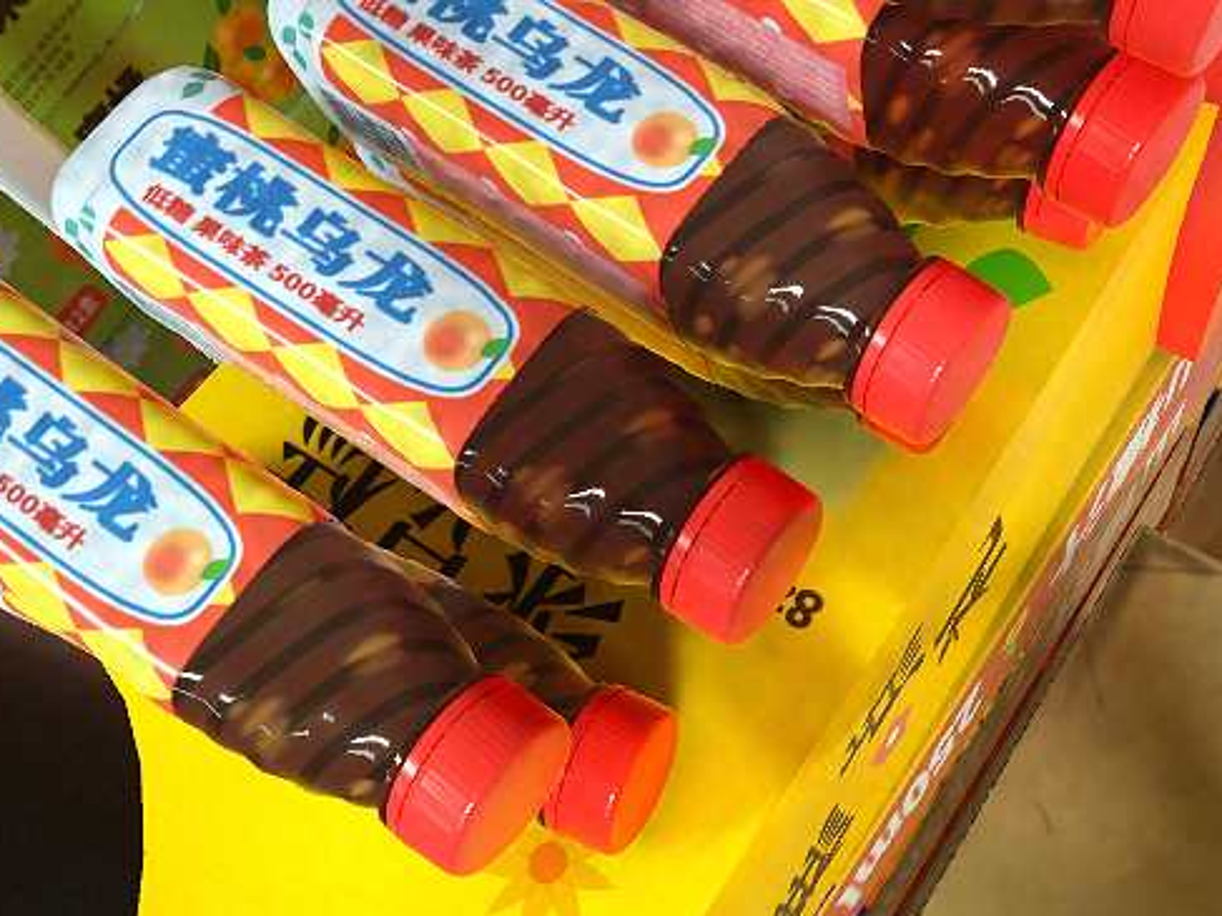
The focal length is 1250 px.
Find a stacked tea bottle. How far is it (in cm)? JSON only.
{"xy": [621, 159], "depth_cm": 28.5}
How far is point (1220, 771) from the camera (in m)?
0.500
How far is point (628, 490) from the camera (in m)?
0.263
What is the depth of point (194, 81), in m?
0.310
